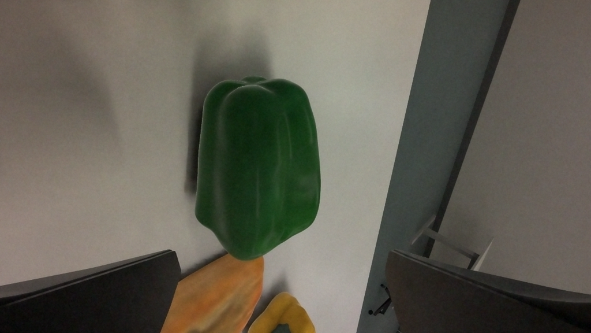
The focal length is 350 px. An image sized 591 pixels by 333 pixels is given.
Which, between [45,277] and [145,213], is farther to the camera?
[145,213]

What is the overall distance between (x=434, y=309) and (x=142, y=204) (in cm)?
16.0

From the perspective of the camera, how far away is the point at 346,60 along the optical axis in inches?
10.97

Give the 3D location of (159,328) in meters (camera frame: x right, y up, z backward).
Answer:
(-0.041, -0.049, -0.104)

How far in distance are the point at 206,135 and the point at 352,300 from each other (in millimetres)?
473

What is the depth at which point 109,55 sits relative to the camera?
0.148 m

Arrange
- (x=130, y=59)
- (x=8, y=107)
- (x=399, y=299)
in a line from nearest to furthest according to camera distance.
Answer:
1. (x=399, y=299)
2. (x=8, y=107)
3. (x=130, y=59)

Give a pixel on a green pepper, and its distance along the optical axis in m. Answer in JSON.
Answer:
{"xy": [274, 145], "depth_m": 0.162}

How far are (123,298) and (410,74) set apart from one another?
0.362 metres

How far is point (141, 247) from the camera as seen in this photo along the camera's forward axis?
202mm

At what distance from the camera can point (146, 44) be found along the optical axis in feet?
0.515

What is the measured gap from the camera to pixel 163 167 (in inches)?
7.50

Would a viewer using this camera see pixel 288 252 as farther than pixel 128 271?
Yes

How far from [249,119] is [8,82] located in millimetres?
89

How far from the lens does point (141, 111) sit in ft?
0.552

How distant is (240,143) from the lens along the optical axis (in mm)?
156

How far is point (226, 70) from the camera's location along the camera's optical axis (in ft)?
0.642

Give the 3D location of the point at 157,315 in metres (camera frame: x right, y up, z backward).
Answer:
(-0.041, -0.044, -0.103)
